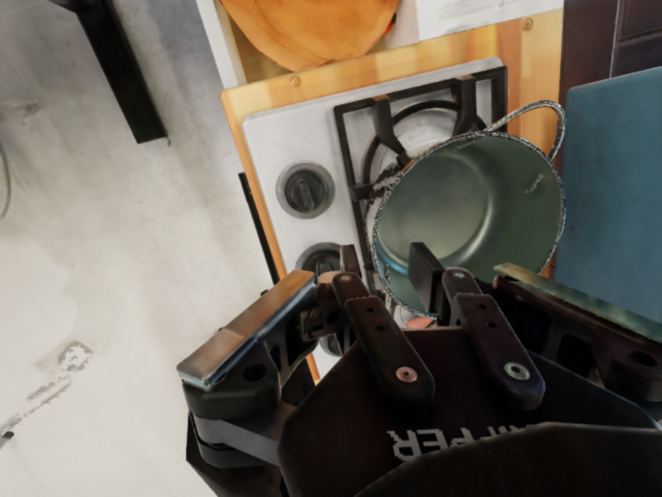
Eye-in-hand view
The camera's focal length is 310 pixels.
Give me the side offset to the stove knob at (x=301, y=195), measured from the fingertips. left by 49 millimetres
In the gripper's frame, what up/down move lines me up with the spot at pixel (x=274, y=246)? down by 43 millimetres
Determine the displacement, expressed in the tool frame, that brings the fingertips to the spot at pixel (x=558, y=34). right by 163 millimetres, up by 135 millimetres, forward by 141 millimetres
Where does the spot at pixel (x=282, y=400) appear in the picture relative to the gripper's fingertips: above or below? below
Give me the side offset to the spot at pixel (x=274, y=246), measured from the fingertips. left by 79 millimetres
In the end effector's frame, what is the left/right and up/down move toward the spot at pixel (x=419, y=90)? right by 43 millimetres, up by 91 millimetres
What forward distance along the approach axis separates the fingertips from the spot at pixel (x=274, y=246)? 124 millimetres
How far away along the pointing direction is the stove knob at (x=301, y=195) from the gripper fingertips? 96 millimetres
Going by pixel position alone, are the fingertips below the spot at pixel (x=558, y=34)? yes
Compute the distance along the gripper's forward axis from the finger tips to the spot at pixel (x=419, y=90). 107 millimetres
